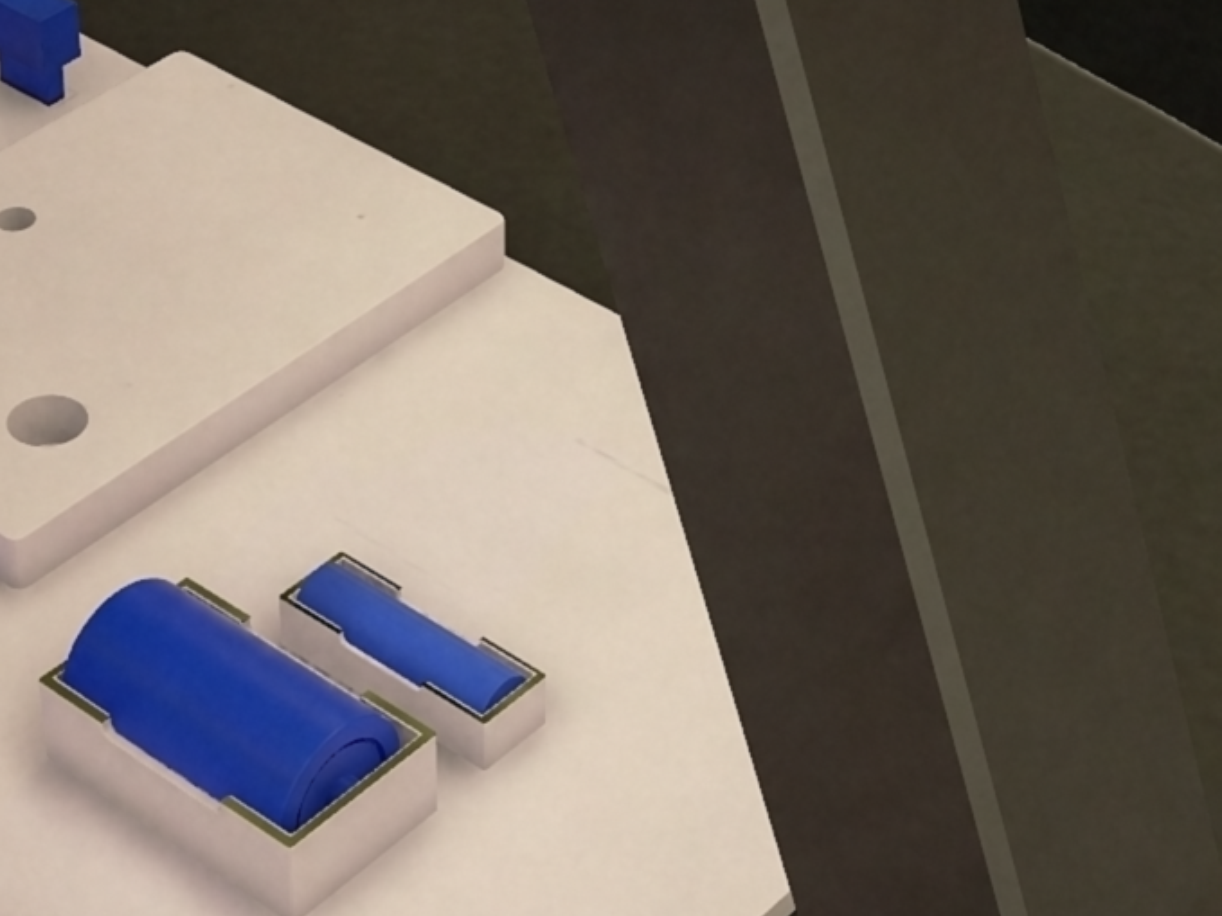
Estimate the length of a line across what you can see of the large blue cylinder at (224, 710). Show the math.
Physical size ~ 6.1 cm
Opposite edges: (85, 622), (350, 789)
Size in pixels = sqrt((350 - 85)**2 + (789 - 622)**2) = 313 px
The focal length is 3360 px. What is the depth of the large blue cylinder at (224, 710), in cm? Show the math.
Depth = focal length * physical size / size in pixels = 3360 * 6.1 / 313 = 65.5 cm
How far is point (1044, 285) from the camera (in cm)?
36.0
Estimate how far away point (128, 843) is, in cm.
62.6
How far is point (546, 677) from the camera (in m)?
0.663
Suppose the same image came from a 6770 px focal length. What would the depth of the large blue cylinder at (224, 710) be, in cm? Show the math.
Depth = focal length * physical size / size in pixels = 6770 * 6.1 / 313 = 131.9 cm
